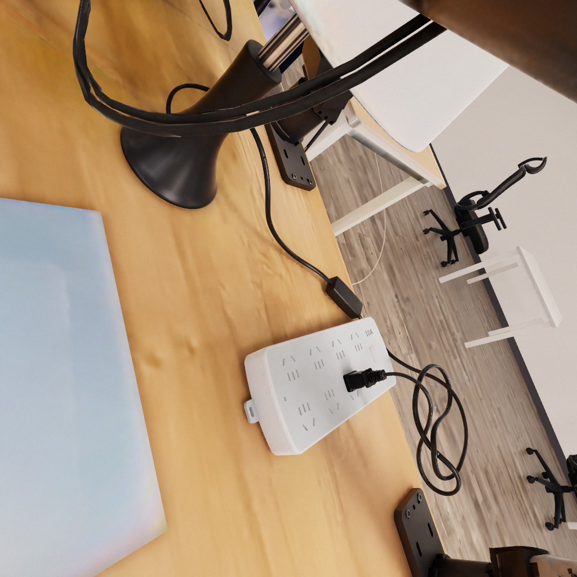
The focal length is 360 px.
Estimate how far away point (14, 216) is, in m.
0.221
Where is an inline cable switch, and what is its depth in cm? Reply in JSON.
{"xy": [346, 305], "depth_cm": 47.0}
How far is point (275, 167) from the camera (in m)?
0.492
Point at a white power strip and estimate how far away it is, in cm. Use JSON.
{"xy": [301, 371], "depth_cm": 33.0}
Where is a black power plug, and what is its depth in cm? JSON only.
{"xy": [358, 382], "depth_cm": 36.6}
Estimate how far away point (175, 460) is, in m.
0.248
